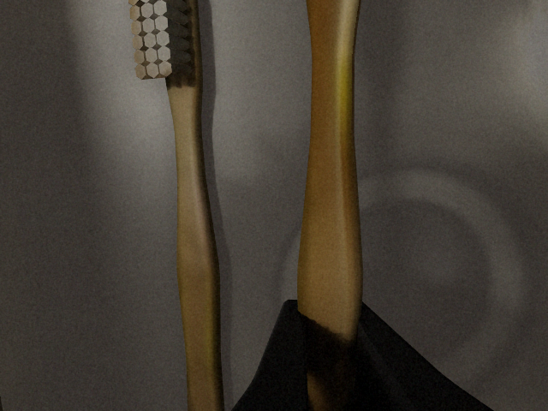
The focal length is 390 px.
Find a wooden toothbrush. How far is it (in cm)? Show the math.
Position in the image: (322, 237)
Endpoints: (304, 205), (358, 205)
Span in pixels = 358 - 304 = 54 px
Actual span ≈ 1.0 cm
Distance from the camera = focal length × actual span / span in pixels = 390 × 1.0 / 54 = 7.2 cm
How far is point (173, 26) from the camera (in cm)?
9.6
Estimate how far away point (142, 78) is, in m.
0.100
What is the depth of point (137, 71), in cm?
10.0
